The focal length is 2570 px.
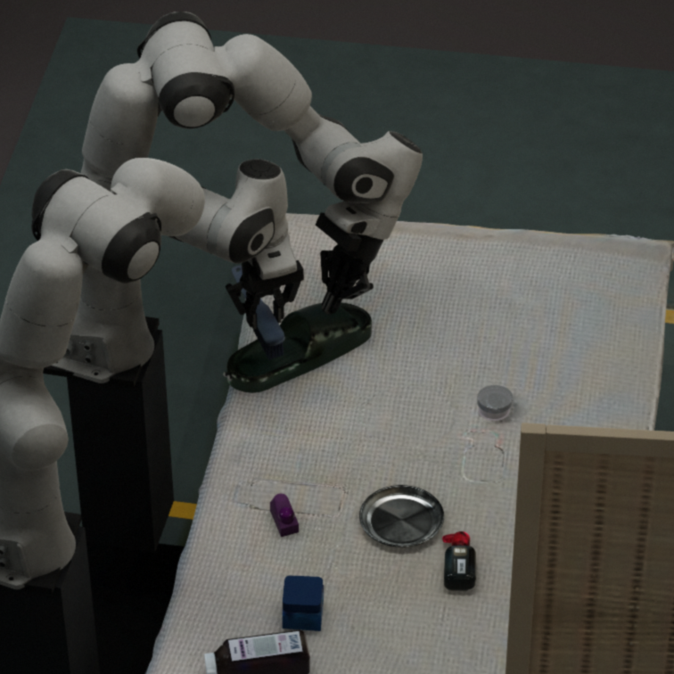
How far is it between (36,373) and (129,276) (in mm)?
264

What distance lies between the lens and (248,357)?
14.989 ft

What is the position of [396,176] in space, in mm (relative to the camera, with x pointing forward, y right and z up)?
(4445, 103, 277)

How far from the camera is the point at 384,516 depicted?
4313 millimetres

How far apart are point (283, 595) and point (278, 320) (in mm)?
586

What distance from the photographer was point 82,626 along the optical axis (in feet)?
14.385

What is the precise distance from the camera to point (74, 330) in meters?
4.530

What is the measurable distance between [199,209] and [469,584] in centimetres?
75.4

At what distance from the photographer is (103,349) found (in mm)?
4528

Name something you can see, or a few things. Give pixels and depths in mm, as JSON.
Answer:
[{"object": "blue-grey utensil", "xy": [268, 336], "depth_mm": 4464}, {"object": "dark green bottle", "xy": [464, 568], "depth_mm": 4184}, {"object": "plate", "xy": [395, 516], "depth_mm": 4313}, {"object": "brown bottle", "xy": [261, 650], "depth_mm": 4027}, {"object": "dark green slipper", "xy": [312, 325], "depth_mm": 4539}, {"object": "blue block", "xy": [303, 615], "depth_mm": 4108}]

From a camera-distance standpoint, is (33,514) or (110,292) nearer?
(33,514)

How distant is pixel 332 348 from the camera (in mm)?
4573

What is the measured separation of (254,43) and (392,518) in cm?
82.6

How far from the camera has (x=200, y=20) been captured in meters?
4.226

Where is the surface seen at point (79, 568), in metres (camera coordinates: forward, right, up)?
(4.309, -0.432, -0.388)

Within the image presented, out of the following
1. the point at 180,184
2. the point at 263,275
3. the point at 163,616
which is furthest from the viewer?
the point at 163,616

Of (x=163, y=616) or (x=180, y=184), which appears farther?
(x=163, y=616)

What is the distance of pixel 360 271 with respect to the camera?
177.98 inches
